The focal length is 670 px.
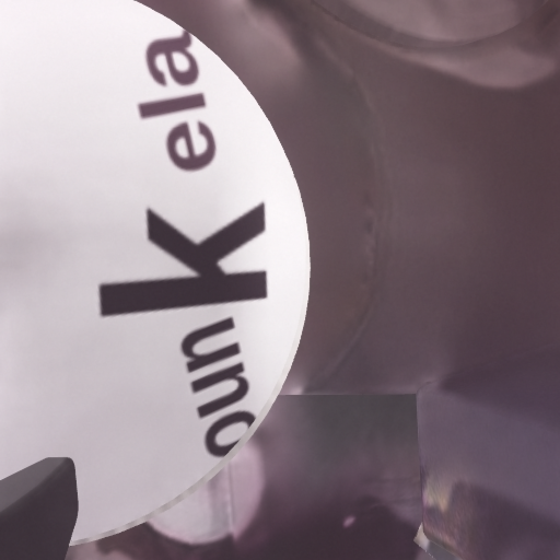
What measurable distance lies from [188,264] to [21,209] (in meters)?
0.044

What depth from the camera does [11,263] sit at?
0.156 metres

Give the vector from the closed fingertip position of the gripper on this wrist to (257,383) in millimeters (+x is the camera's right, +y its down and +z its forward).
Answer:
(-17, -4, 86)

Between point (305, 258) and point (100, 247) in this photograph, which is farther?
point (305, 258)

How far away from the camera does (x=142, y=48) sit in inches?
6.61

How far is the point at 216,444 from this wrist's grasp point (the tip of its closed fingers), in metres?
0.086

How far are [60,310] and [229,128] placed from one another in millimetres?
65

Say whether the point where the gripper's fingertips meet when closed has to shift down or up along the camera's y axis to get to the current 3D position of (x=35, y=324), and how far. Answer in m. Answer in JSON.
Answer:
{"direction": "up", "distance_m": 0.023}

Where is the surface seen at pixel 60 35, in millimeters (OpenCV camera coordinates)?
(-51, -57, 158)

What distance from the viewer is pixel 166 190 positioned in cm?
17.4

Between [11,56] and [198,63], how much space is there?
1.82 inches

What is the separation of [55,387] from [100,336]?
0.64 inches

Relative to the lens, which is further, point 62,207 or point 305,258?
point 305,258

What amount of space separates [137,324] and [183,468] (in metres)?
0.043

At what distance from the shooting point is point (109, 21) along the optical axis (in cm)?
16.3

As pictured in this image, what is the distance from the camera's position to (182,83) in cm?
17.4

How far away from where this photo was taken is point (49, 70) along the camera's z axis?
0.515 ft

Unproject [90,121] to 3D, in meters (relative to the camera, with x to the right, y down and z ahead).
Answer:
(-0.046, -0.038, 0.163)

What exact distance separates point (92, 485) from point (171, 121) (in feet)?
0.312

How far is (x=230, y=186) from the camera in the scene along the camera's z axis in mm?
184

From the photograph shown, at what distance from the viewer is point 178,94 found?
0.174 m

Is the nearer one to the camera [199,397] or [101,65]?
[101,65]

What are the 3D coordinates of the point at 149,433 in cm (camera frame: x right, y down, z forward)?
(-3.5, 4.1, 17.8)

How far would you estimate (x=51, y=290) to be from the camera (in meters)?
0.162
